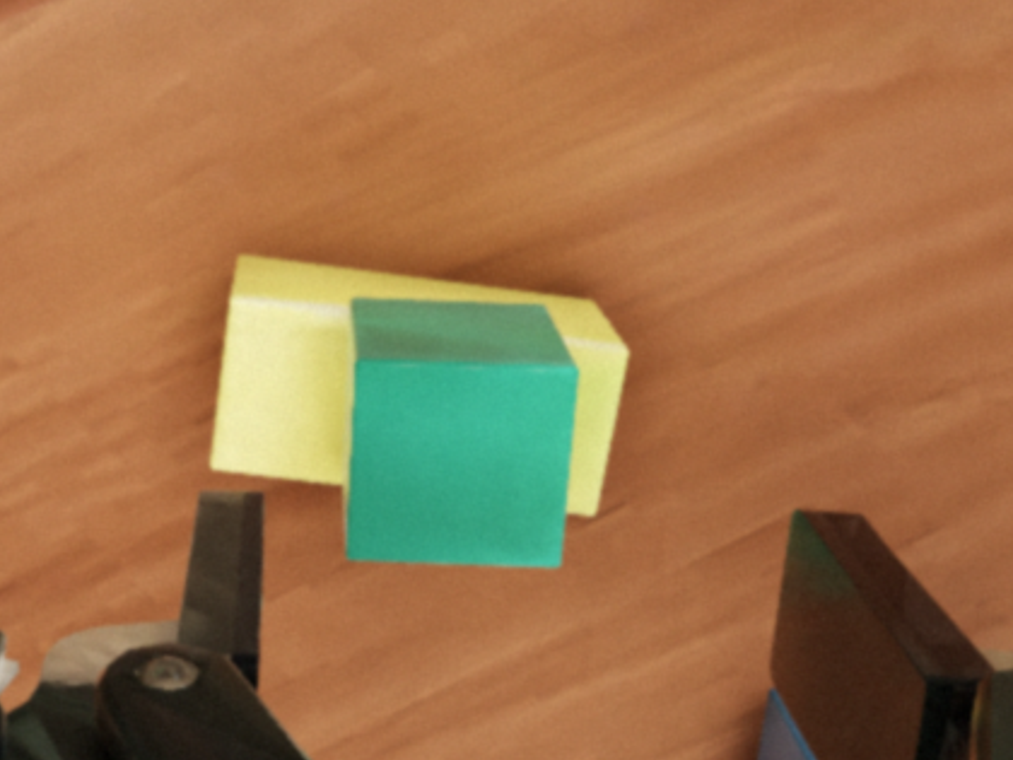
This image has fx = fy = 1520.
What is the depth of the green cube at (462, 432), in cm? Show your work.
True span ≈ 3.0 cm
Edges: (345, 428), (573, 437)
Apparent span = √((573 − 345)² + (437 − 428)²) = 228 px
Depth = focal length × true span ÷ apparent span = 1520 × 3.0 ÷ 228 = 20.0 cm
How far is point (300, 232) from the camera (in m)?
0.252
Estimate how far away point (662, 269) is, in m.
0.254
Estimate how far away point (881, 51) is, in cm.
24.4
